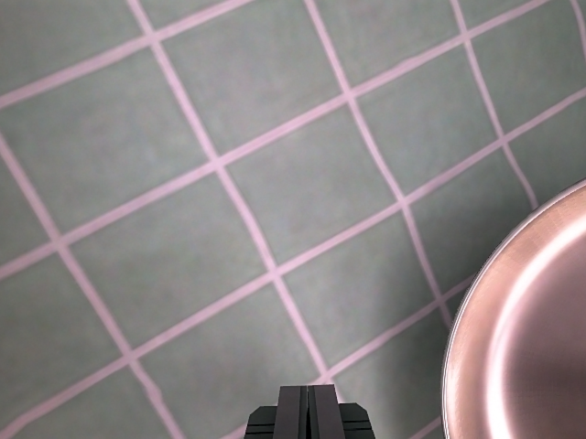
the spot at pixel (529,396) z-depth (inches): 6.9
the spot at pixel (543,369) distance from lens (inches): 6.8
farthest of the spot at pixel (295,428) and the spot at pixel (525,233): spot at pixel (525,233)
the spot at pixel (310,387) distance from lens (inches): 5.7
camera depth of the spot at pixel (582,421) (inches): 6.8
3D distance between the spot at pixel (582,421) and the spot at pixel (543,369) (inches): 0.8
